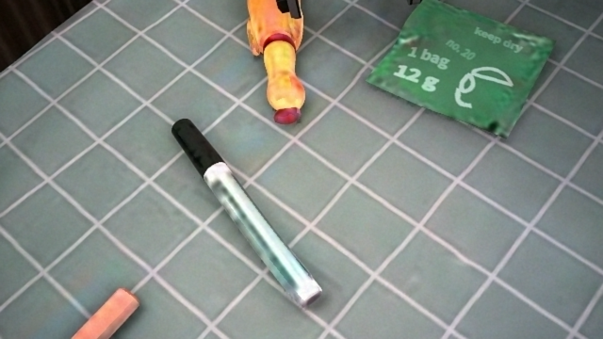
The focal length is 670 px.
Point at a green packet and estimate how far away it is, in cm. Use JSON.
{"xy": [467, 87], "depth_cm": 42.0}
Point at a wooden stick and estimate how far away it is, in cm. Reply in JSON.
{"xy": [111, 323], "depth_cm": 34.0}
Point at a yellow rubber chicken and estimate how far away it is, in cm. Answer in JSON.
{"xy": [268, 25], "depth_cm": 43.1}
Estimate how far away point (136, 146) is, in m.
0.418
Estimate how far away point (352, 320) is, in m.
0.347
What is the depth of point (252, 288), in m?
0.360
